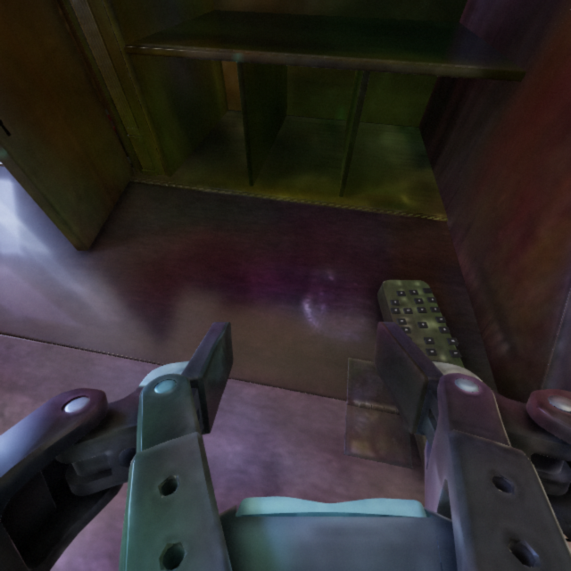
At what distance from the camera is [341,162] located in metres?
0.381

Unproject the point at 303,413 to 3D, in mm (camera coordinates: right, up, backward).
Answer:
(13, -88, -177)

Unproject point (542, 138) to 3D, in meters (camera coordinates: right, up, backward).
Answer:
(0.183, 0.105, -0.185)

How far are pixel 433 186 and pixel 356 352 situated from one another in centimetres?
27.4

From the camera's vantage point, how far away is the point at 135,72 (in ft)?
0.863

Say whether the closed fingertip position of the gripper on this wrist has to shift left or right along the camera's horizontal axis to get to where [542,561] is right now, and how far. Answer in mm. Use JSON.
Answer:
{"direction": "right", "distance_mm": 22}

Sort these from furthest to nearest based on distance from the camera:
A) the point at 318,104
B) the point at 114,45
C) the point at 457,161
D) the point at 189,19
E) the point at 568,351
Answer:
the point at 318,104 > the point at 189,19 > the point at 457,161 > the point at 114,45 > the point at 568,351

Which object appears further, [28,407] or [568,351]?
[28,407]

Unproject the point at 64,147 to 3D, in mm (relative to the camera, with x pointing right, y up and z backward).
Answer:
(-202, 126, -237)

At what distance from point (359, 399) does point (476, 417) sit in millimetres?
137

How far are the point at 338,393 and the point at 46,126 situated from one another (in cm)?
32.2

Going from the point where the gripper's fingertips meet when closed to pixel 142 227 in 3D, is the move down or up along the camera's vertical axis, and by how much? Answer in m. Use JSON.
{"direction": "up", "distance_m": 0.088}

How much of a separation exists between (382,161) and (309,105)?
19.2 centimetres

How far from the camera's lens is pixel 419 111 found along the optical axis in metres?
0.447

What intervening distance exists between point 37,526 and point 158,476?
4.2 centimetres

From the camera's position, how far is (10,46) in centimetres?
19.0

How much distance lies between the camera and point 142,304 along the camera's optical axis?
0.228 m

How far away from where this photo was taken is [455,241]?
11.03 inches

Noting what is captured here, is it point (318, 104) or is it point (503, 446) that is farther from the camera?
point (318, 104)

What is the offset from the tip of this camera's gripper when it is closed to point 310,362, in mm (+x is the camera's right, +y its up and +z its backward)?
(12, -36, -82)

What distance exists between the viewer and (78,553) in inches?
5.42

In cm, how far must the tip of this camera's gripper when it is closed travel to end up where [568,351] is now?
16.3

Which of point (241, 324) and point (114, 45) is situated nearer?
point (241, 324)

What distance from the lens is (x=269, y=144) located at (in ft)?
1.292

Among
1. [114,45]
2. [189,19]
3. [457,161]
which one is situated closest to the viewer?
[114,45]

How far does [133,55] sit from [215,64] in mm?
213

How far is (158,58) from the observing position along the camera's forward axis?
0.958 ft
